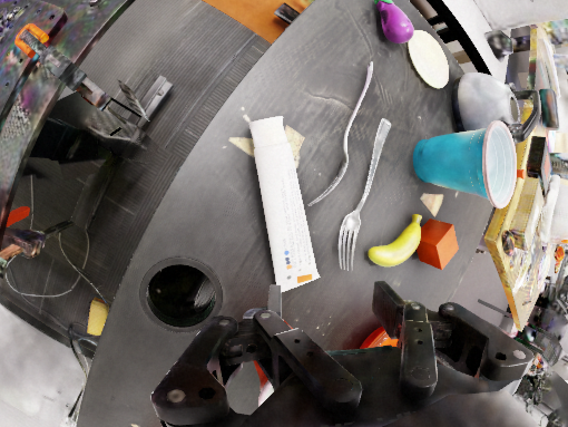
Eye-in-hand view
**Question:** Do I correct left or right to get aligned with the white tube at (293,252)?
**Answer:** left

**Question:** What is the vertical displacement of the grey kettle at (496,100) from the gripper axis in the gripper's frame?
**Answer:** up: 212 mm

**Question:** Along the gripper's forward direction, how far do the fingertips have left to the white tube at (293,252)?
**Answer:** approximately 94 mm

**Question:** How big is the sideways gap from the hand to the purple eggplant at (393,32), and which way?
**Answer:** right: 109 mm

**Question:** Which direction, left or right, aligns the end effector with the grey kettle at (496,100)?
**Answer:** right

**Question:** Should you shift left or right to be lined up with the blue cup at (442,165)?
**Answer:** right

